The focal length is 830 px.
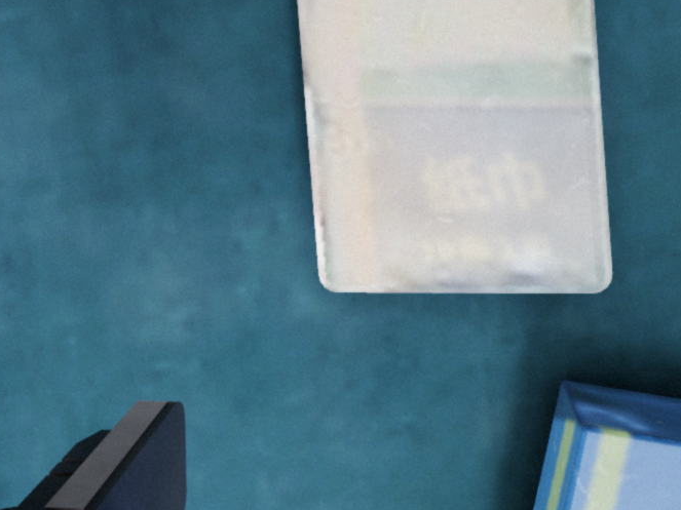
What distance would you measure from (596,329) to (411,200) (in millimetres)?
83

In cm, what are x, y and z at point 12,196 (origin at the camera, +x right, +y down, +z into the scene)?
(-10.5, -1.9, 27.5)

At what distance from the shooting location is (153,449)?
0.427ft

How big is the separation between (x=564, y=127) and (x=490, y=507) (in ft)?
0.424

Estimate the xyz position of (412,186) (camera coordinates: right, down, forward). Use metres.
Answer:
(0.019, -0.018, 0.216)

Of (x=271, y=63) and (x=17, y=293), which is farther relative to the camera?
(x=17, y=293)

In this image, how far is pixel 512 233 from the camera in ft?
0.700

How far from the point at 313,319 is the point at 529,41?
4.45 inches

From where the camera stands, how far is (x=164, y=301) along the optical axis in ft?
0.900

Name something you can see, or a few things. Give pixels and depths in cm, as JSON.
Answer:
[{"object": "long whitish block", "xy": [388, 18], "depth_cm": 21.0}]

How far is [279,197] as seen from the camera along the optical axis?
265 millimetres

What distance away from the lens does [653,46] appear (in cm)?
24.3

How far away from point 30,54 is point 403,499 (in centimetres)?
18.5

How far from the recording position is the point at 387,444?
0.272 metres

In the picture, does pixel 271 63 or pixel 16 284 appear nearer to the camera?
pixel 271 63

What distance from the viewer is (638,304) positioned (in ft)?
0.837

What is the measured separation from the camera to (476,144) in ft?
0.694
